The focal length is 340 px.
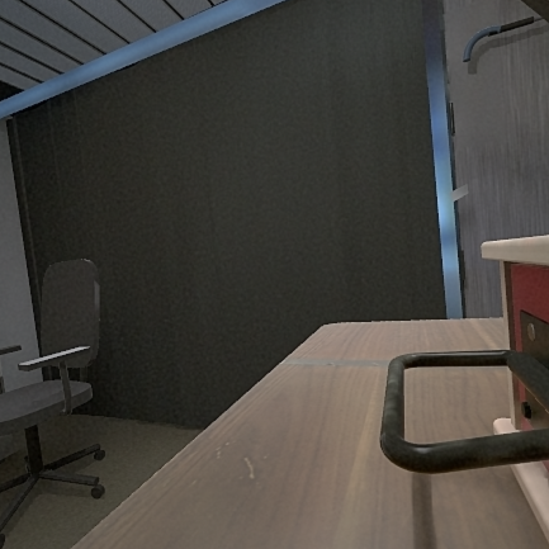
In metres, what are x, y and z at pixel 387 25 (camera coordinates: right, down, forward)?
(0.496, -1.090, 1.521)

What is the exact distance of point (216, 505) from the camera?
160 mm

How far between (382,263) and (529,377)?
152.5cm

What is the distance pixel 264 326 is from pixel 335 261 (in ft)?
1.753

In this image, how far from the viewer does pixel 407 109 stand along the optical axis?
1515mm

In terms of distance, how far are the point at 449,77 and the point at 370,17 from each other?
0.448 meters

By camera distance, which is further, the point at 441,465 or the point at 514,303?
the point at 514,303

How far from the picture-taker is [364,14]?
5.105 ft

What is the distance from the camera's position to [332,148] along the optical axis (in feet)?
5.334

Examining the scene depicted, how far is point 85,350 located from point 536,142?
82.79 inches

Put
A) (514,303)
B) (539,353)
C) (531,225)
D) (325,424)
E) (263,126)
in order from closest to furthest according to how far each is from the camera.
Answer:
(539,353) < (514,303) < (325,424) < (531,225) < (263,126)

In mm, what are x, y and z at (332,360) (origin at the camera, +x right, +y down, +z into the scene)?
(64, 95, 369)

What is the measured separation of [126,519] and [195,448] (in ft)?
0.201

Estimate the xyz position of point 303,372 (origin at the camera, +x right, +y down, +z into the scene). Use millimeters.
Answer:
(30, 100, 341)

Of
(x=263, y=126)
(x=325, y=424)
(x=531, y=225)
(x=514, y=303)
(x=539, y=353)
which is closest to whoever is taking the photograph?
(x=539, y=353)

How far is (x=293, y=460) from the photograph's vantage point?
19.0cm

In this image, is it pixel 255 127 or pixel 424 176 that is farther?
pixel 255 127

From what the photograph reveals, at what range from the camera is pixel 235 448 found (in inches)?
8.26

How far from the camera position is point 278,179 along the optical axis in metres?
1.761

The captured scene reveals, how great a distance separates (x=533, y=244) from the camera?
114 mm

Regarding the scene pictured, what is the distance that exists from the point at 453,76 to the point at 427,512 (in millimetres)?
1789

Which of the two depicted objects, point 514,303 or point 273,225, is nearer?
point 514,303

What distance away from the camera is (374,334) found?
47.1 centimetres
